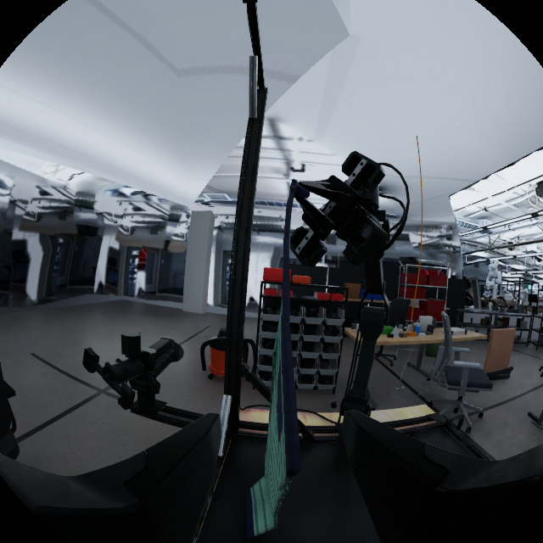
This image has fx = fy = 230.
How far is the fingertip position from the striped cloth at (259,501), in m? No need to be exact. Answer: 0.42 metres
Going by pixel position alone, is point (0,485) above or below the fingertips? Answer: Below
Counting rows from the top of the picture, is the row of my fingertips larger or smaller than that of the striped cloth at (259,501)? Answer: Smaller
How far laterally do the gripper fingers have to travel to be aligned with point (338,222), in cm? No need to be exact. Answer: 10 centimetres to the right
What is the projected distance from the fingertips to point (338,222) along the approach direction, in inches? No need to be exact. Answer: 11 inches
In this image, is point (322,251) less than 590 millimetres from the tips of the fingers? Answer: Yep
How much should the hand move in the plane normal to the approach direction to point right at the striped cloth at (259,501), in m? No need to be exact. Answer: 0.03 metres to the left and 0.37 metres down
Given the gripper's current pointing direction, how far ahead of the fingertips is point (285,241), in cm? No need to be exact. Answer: 10 centimetres
